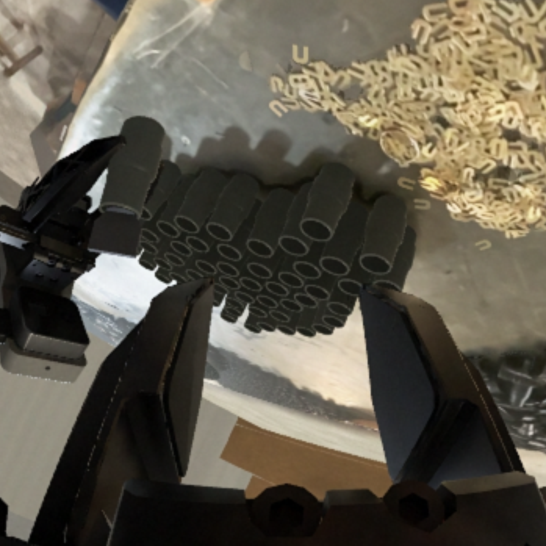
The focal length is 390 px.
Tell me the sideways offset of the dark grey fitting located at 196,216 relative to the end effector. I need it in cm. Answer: Roughly 5.5cm to the left.
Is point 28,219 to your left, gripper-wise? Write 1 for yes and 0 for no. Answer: 1
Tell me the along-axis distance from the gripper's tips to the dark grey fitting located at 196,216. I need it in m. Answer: Approximately 0.175m.
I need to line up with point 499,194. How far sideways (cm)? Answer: 12.8cm to the right, roughly.
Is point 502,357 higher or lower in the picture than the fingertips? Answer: Point 502,357 is lower in the picture.
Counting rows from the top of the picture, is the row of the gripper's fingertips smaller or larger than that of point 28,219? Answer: The row number is larger for the gripper's fingertips.
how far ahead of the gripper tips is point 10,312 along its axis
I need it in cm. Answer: Estimated 5.6cm.
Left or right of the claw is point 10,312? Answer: Left, as far as I can tell.
